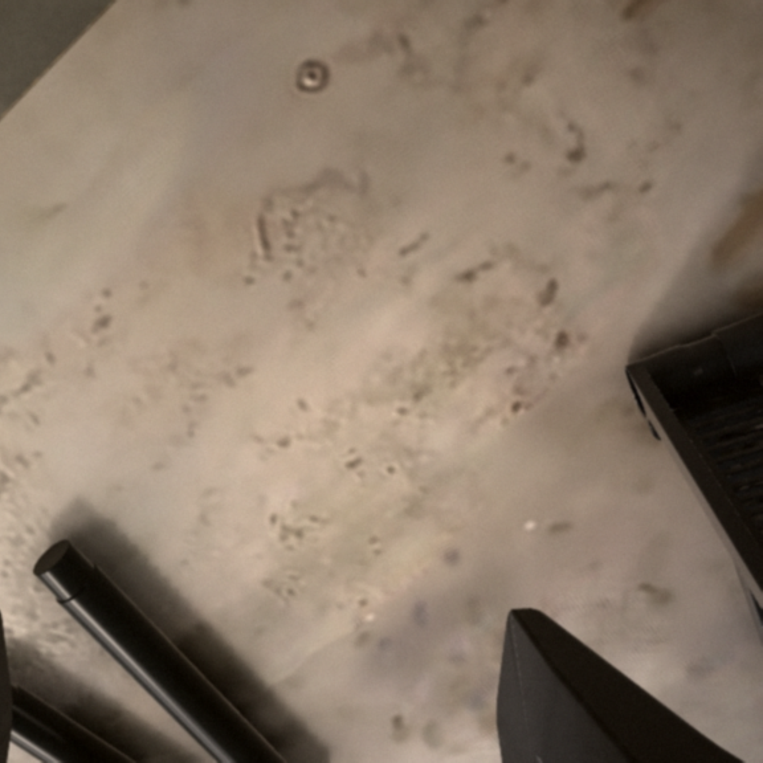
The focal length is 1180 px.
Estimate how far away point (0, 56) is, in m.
0.76
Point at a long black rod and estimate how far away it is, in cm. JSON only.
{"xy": [162, 677], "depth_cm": 39.1}
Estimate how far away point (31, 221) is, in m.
0.34
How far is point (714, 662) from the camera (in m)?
0.41
